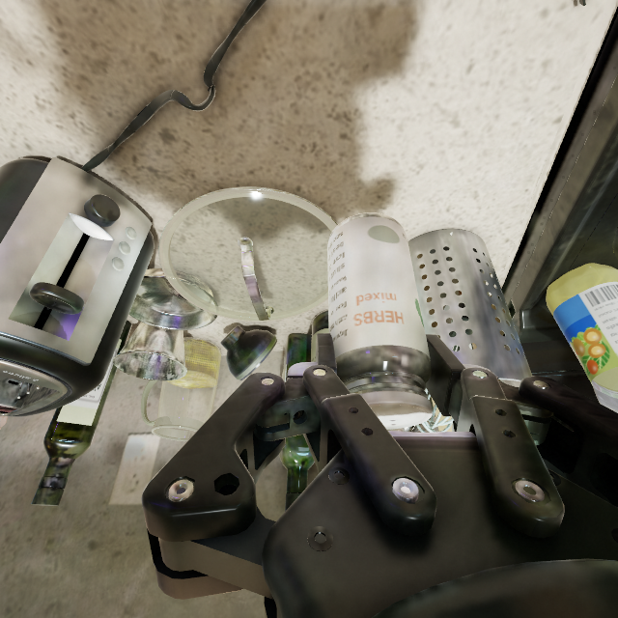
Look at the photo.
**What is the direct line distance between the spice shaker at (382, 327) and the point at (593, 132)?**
Approximately 270 millimeters.

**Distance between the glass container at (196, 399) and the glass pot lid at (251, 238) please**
Approximately 328 millimeters.

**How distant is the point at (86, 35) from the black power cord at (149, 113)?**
Approximately 58 millimeters.

